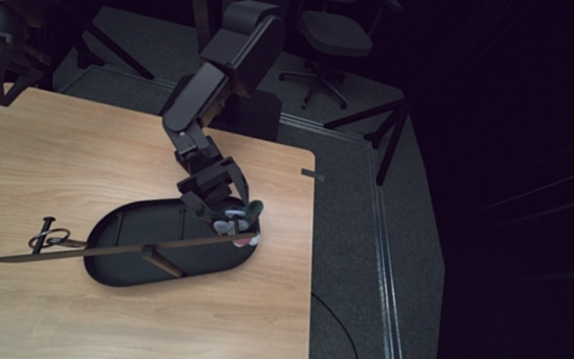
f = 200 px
1. I need to know which of the dark green peg stand at [139, 258] and the silver carabiner keychain at [50, 241] is farther from the camera.
dark green peg stand
2. What's the z-distance of point [508, 183] from the camera, in cm? No need to be exact.
103
3. Which is at less depth: point [545, 58] or point [272, 76]?
point [545, 58]
